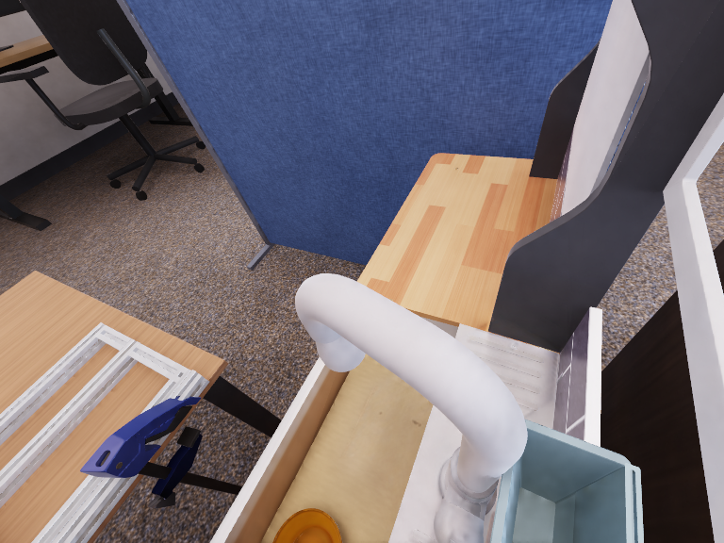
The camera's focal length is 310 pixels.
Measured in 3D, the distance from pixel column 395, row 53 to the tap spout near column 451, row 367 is 25.6 inches.
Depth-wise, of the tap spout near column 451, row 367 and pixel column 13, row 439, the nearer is the tap spout near column 451, row 367.
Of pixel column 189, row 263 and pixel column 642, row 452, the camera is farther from pixel column 189, row 263.
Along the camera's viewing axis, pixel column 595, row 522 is 6.0 inches out.
